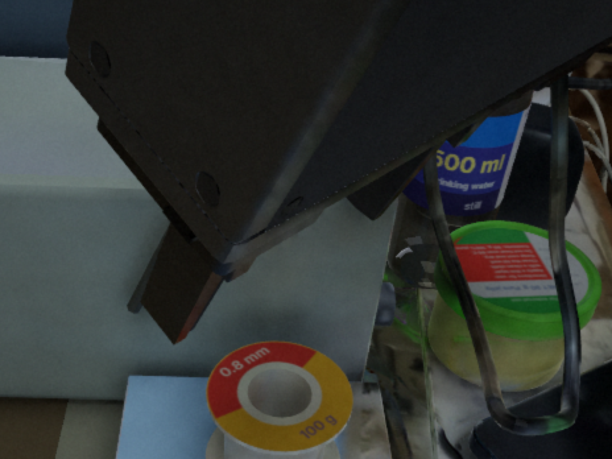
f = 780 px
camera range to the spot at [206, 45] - 10.1 cm
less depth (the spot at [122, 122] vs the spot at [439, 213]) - the spot at [122, 122]
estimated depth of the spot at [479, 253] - 36.1 cm
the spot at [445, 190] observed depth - 38.7 cm
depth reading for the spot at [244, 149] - 10.4 cm
